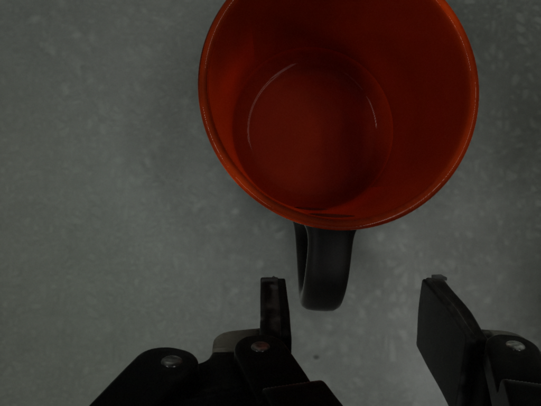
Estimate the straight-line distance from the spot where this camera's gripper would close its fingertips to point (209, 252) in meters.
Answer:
0.094

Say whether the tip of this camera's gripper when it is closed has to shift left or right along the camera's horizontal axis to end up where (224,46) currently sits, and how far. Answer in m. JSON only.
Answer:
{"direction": "left", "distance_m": 0.040}

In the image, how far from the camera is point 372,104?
0.243m

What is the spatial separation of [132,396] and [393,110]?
171 millimetres

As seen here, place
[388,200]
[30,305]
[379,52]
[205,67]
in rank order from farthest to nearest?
[30,305] → [379,52] → [388,200] → [205,67]

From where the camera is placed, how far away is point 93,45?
24.6 centimetres

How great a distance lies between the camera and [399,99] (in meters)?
0.222

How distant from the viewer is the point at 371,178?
0.238 meters

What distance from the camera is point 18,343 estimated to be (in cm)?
23.9

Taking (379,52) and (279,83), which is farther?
(279,83)

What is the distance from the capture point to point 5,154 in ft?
0.795

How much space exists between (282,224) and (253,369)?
139 mm

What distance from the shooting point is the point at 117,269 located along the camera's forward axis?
0.242 m

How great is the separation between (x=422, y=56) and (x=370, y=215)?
2.62 inches

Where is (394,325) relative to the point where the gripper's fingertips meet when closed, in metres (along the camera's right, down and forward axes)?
(0.032, 0.024, 0.079)

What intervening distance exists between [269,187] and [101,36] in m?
0.104

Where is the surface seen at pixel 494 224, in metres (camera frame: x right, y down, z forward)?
(0.105, 0.010, 0.250)

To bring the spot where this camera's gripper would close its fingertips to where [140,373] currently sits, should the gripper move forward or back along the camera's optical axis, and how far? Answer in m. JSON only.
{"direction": "back", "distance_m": 0.060}

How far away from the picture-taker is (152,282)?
24.3cm

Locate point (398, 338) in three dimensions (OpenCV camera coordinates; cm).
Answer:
(5.9, 6.2, 24.6)

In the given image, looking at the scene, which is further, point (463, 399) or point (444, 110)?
point (444, 110)

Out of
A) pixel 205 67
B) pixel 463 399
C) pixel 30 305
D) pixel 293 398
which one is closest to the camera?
pixel 293 398

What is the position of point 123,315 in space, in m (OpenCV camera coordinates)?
(-0.066, 0.051, 0.242)

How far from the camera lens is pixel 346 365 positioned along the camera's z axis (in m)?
0.245

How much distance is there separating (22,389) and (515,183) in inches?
9.62

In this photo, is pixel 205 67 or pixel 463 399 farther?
pixel 205 67

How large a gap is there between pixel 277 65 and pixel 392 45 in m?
0.057
